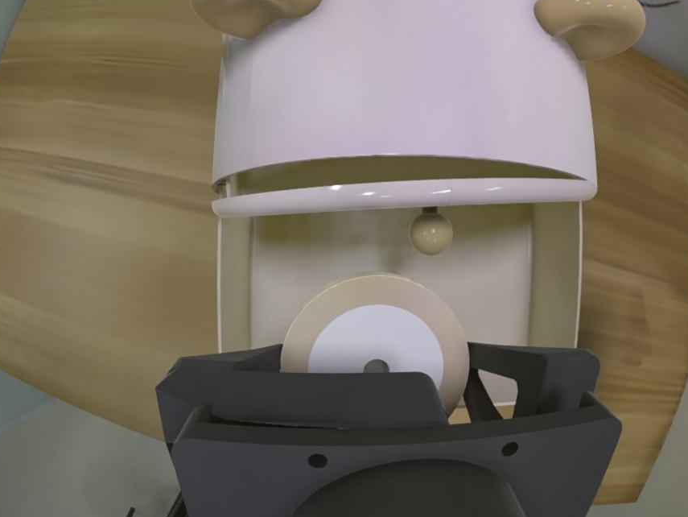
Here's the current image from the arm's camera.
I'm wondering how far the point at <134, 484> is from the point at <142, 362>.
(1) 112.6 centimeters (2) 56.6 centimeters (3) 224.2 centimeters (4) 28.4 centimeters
1

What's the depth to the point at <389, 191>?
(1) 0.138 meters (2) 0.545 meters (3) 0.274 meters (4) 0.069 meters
1

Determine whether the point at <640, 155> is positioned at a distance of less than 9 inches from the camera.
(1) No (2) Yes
1

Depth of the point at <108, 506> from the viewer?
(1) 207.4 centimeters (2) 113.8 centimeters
2

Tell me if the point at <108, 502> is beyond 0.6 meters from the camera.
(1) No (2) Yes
2

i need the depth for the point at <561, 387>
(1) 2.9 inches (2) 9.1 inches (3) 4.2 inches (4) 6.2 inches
3

